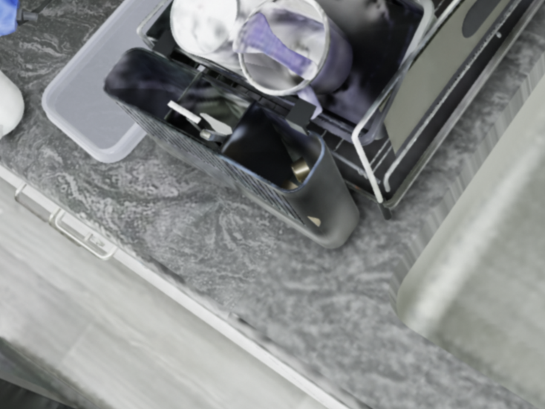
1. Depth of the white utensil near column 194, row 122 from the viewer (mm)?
891 mm
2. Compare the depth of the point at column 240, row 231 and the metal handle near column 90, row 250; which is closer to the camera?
the point at column 240, row 231
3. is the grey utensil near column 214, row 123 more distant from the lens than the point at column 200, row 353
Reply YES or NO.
NO
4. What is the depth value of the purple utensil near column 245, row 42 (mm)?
881 mm
